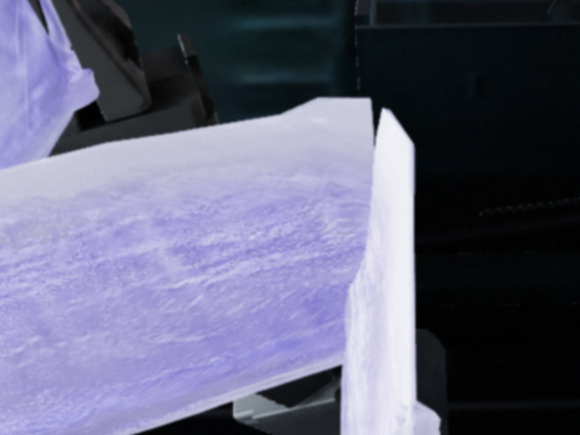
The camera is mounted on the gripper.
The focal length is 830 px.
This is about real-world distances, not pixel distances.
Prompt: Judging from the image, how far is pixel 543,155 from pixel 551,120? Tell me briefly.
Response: It comes to 0.08 m.

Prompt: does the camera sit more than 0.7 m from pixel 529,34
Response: Yes

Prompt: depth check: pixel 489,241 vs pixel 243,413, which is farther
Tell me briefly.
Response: Farther: pixel 489,241

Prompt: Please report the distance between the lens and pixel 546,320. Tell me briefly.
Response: Close to 1.79 m.

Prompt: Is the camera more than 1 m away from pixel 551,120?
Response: Yes

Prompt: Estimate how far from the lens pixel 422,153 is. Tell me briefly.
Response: I'd estimate 1.80 m.

